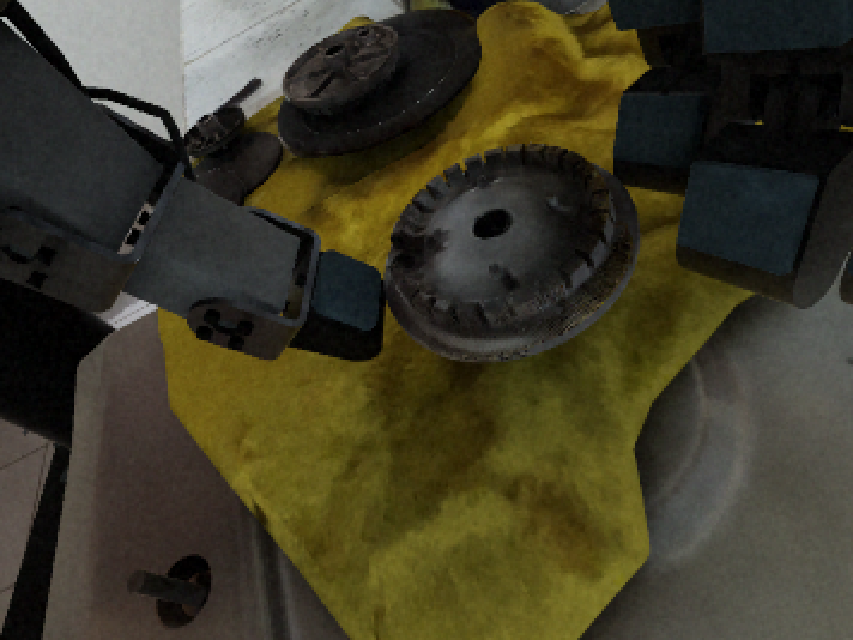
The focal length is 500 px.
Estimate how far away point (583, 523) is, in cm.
12.2
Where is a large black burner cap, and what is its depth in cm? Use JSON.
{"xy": [427, 61], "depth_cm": 28.2}
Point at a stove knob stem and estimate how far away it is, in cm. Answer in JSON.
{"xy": [176, 588], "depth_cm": 15.5}
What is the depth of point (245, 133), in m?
0.358
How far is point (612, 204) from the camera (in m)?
0.122
